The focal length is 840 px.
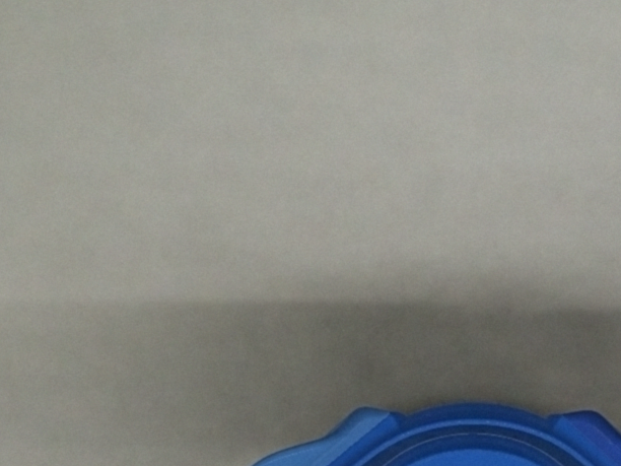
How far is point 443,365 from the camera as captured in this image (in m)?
0.171

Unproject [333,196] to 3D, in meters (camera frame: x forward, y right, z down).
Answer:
(0.159, 0.005, -0.007)

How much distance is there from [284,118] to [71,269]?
0.054 meters

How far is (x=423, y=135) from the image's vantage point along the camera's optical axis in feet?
0.498

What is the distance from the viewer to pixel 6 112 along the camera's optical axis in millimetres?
163

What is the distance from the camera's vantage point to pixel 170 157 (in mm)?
162

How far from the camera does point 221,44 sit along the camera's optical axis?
0.497 ft

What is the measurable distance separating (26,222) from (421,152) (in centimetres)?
7.7

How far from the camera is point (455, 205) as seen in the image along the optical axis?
0.512 feet

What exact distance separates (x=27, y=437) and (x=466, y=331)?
99 mm

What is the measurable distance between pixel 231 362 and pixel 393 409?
0.115 ft

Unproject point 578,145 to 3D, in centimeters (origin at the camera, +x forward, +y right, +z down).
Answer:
(14.8, 4.8, -1.6)

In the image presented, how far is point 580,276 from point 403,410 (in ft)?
0.157

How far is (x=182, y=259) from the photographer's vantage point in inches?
6.69

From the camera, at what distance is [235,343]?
6.93 inches

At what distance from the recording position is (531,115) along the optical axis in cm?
14.7

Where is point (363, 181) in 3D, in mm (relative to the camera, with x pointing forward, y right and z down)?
(157, 10, -10)

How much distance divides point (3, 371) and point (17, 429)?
1.5cm
